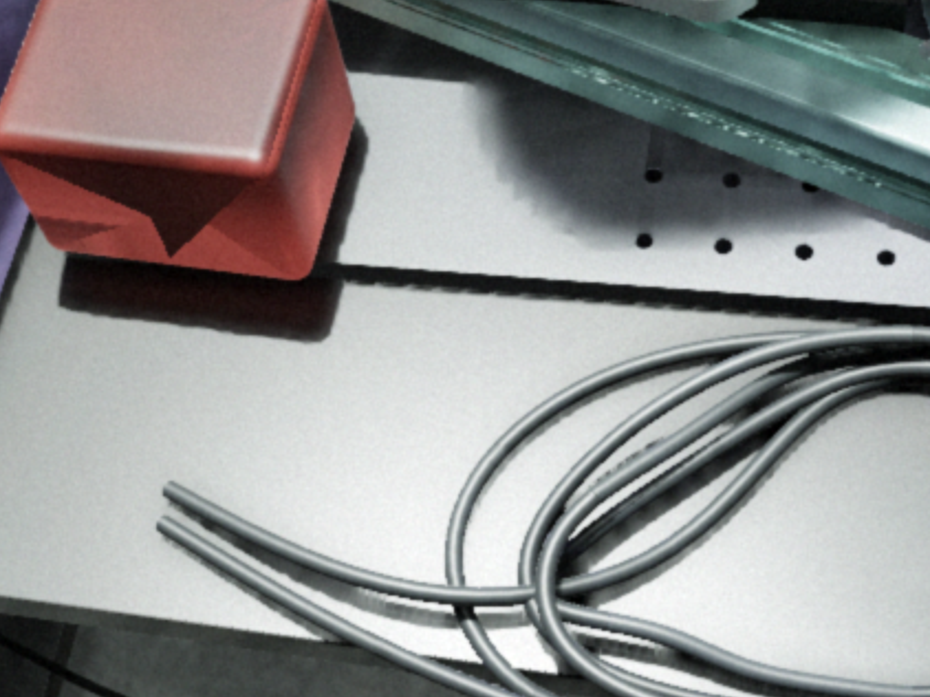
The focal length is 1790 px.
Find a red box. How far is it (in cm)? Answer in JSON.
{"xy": [131, 87], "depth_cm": 55.5}
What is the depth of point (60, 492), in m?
0.59
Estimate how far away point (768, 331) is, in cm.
56.8
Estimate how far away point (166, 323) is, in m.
0.61
